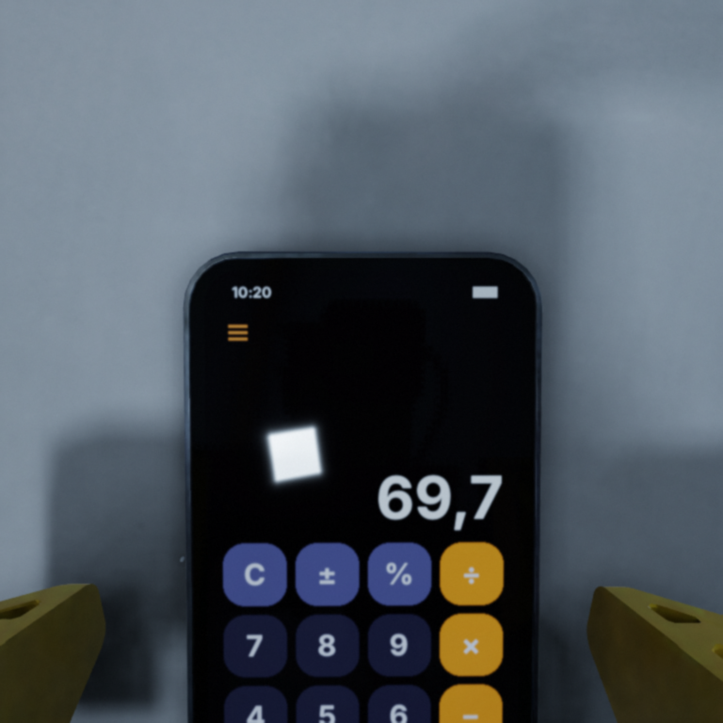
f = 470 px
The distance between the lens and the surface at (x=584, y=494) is 0.109m.
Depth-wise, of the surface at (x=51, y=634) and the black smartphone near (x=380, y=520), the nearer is the surface at (x=51, y=634).
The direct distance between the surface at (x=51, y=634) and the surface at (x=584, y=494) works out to 0.109m.
